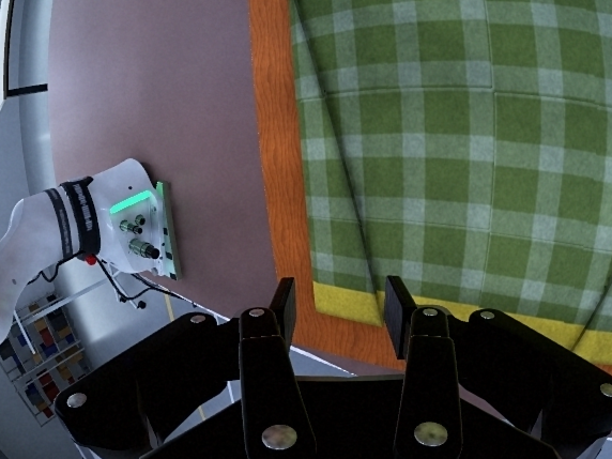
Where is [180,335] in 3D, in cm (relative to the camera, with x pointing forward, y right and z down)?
(8.5, -3.7, 3.0)

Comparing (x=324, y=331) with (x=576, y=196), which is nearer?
(x=576, y=196)

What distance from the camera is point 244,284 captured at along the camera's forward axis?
0.459 meters

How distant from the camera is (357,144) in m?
0.198

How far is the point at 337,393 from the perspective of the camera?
0.209 feet

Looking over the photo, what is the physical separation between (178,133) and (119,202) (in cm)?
13.9

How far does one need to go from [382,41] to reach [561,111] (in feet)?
0.365

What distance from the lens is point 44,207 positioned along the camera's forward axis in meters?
0.355

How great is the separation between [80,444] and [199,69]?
440 millimetres

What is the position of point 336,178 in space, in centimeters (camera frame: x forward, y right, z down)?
(20.8, 2.0, -3.4)

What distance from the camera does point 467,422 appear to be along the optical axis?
5.0cm

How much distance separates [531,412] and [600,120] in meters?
0.156

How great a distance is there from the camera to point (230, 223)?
17.13 inches

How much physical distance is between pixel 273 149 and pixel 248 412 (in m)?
0.211

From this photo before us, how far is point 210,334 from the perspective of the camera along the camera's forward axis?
0.092 m

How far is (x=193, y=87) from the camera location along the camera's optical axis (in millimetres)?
401

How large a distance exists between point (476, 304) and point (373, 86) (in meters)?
0.154

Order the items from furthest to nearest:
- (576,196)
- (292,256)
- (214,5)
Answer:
(214,5) → (292,256) → (576,196)

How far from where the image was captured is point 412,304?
106 millimetres

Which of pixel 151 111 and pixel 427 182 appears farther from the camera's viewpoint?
pixel 151 111

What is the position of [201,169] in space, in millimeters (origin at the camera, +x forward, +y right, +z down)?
(436, -148, -86)

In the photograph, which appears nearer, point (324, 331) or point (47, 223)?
point (324, 331)

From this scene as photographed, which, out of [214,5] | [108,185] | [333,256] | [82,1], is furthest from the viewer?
[82,1]
